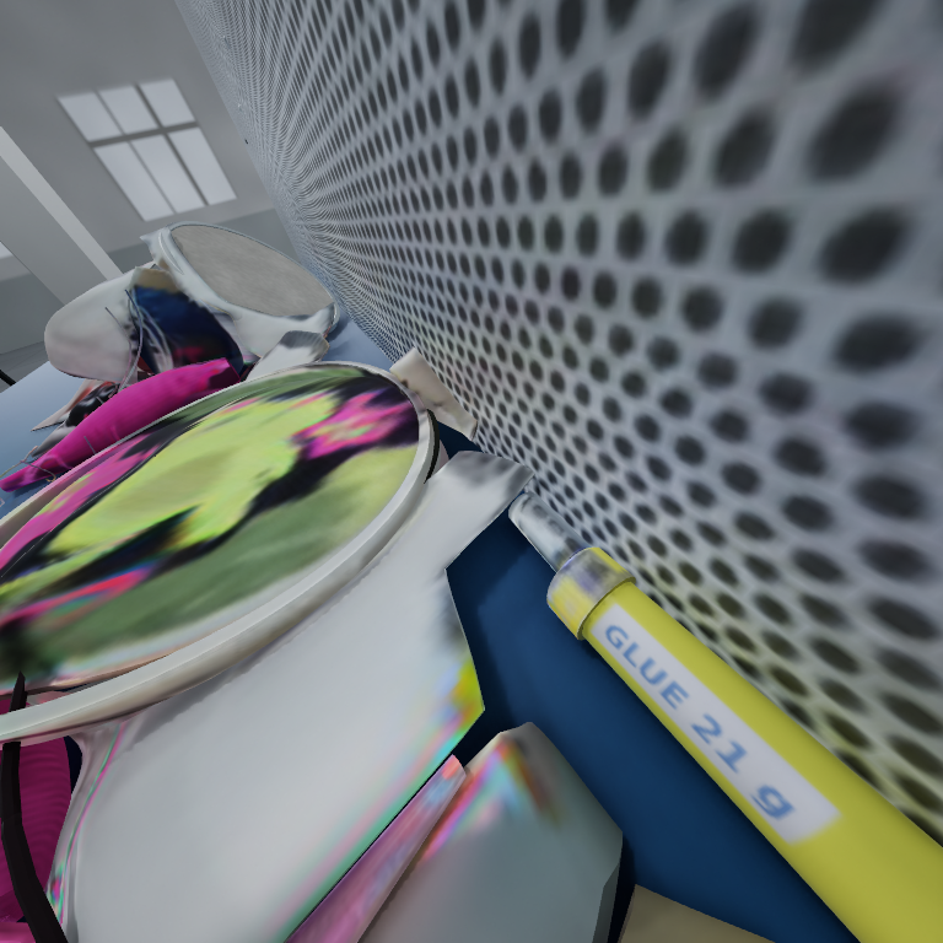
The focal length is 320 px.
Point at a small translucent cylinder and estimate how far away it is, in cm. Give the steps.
Location: (548, 523)
Edge pixels: (530, 542), (560, 517)
Span in the image = √((560 − 530)² + (542 − 517)²) = 39 px
Real span ≈ 1.8 cm
Distance from the camera = focal length × real span ÷ span in the image = 320 × 1.8 ÷ 39 = 14.8 cm
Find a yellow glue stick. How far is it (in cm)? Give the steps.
Location: (758, 772)
Edge pixels: (738, 806), (810, 734)
Span in the image = √((810 − 738)² + (806 − 734)²) = 102 px
Real span ≈ 2.4 cm
Distance from the camera = focal length × real span ÷ span in the image = 320 × 2.4 ÷ 102 = 7.5 cm
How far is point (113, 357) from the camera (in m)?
0.325
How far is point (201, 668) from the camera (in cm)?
10.5
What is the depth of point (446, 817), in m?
0.082
